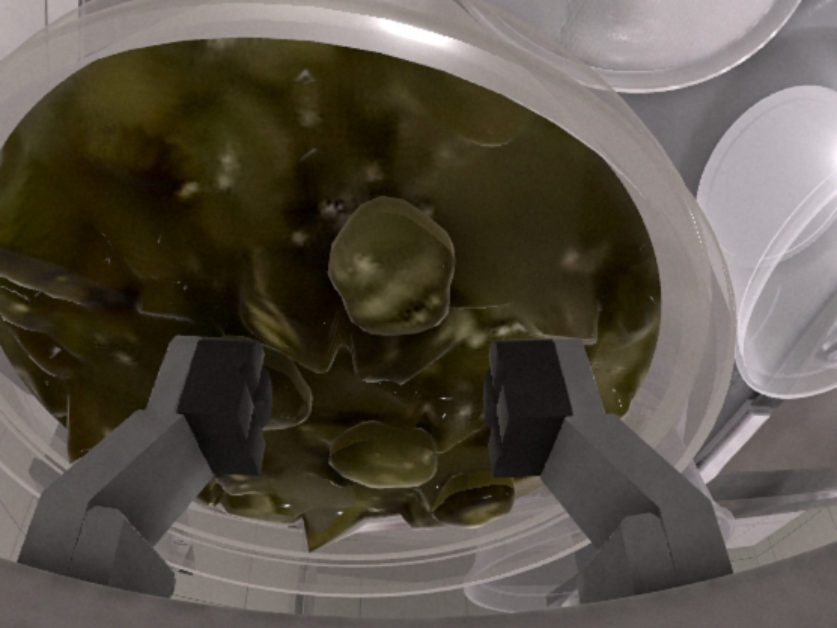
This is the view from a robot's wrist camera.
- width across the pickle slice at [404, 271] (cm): 2.2
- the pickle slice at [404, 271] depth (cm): 9.8
